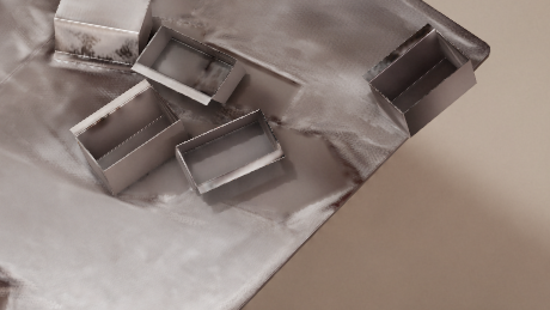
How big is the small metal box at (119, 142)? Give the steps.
True span ≈ 10.6 cm
Edge pixels: (88, 164), (172, 108)
Apparent span = √((172 − 88)² + (164 − 108)²) = 101 px
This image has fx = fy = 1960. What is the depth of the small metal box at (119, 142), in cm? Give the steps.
Depth = focal length × true span / apparent span = 1960 × 10.6 / 101 = 205.7 cm
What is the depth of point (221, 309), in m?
1.991
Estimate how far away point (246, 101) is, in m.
2.117
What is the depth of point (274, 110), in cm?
210.8
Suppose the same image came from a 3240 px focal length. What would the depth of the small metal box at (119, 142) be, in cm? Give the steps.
Depth = focal length × true span / apparent span = 3240 × 10.6 / 101 = 340.0 cm
